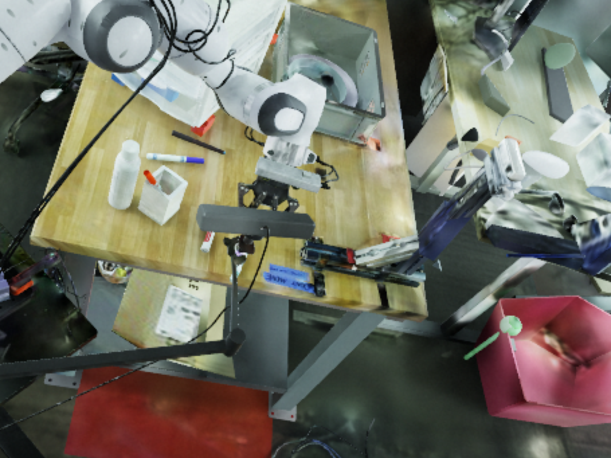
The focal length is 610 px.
the spot at <423, 365> depth value	2.31 meters.
the white spray can at <121, 175> z-depth	1.21 meters.
farther object (the white box at <155, 206> | the spot at <339, 337>)	The spot at <339, 337>.
